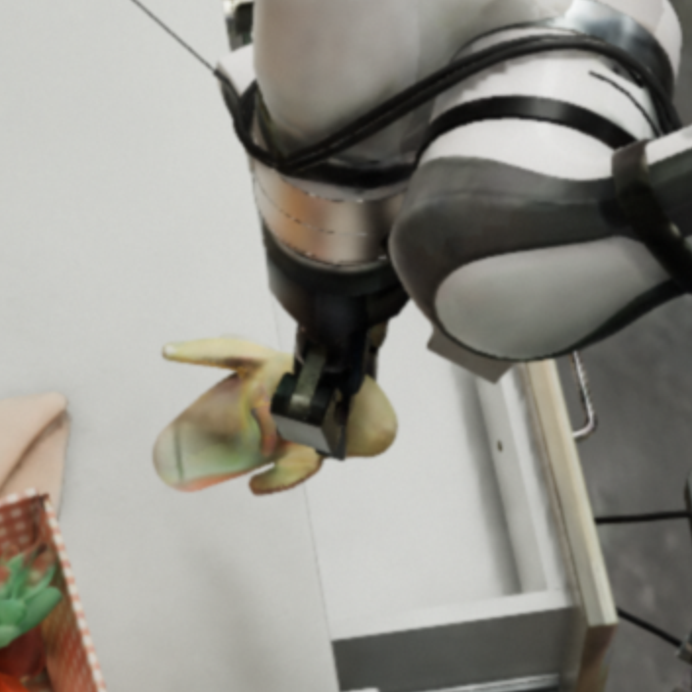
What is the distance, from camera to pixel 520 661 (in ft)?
4.937

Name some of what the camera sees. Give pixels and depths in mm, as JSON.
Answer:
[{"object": "yellow plush toy", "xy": [240, 426], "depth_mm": 1239}]

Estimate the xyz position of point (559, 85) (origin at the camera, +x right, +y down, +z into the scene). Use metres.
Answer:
(0.084, -0.103, 0.957)

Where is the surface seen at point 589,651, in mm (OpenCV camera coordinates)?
(146, 184, 1440)

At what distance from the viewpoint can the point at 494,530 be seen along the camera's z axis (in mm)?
1590

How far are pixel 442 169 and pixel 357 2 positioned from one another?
0.074m

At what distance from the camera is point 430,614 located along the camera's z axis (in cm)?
145.0

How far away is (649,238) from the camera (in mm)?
909

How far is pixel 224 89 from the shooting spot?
112.8cm

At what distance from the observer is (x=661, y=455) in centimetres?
246.2

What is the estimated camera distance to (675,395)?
2503 mm

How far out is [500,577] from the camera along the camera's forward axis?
1570 millimetres
